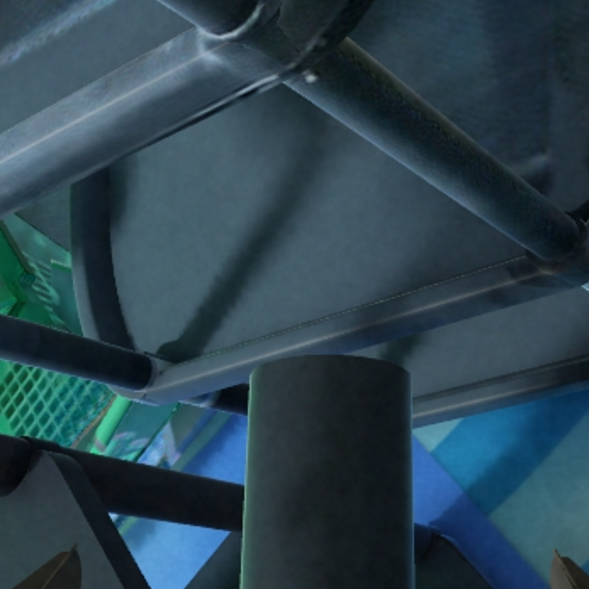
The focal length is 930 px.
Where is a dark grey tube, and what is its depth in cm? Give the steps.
Location: (330, 579)
Edge pixels: (243, 538), (414, 538)
Size in pixels = 414 - 243 = 171 px
Physical size ≈ 2.6 cm
Depth = focal length * physical size / size in pixels = 930 * 2.6 / 171 = 14.1 cm
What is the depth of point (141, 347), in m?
0.66
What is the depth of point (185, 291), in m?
0.64
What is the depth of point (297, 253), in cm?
59.1
